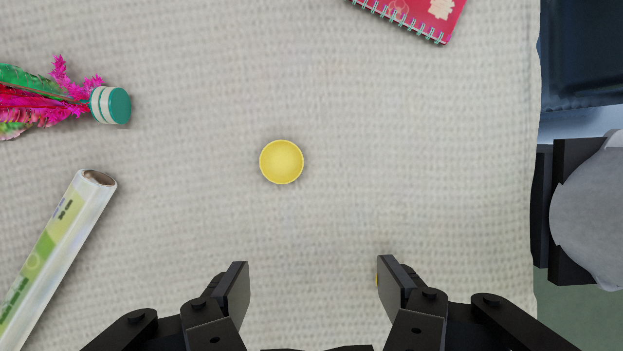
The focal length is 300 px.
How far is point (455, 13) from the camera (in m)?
0.313
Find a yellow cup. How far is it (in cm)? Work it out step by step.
Pixel: (282, 156)
Endpoints: (259, 162), (303, 162)
Apparent span = 303 - 259 = 44 px
True span: about 4.7 cm
Distance from the camera = focal length * true span / apparent span = 300 * 4.7 / 44 = 32.0 cm
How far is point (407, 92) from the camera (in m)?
0.335
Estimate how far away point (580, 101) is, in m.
0.464
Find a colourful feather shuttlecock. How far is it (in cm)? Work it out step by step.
Pixel: (114, 105)
Endpoints: (56, 56), (65, 118)
Apparent span = sqrt((65 - 56)^2 + (118 - 56)^2) = 63 px
True span: about 6.5 cm
Distance from the camera = focal length * true span / apparent span = 300 * 6.5 / 63 = 31.0 cm
